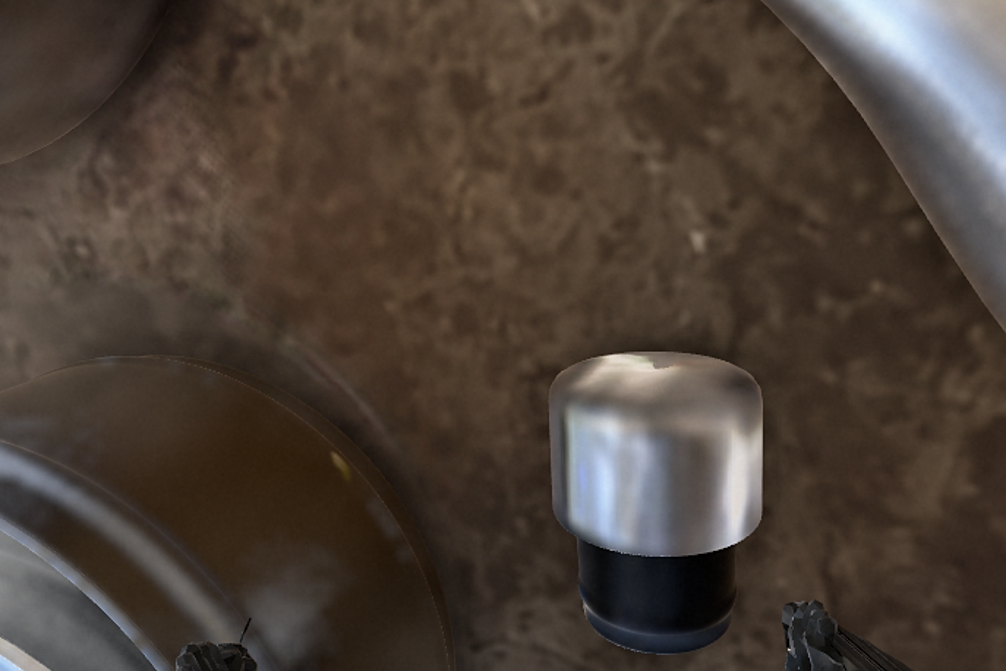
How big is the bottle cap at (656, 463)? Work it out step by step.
Physical size ≈ 5.1 cm
Edges: (656, 351), (656, 653)
Apparent size = 653 - 351 = 302 px
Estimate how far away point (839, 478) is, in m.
0.157
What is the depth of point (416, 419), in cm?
17.9
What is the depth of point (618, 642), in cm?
14.2
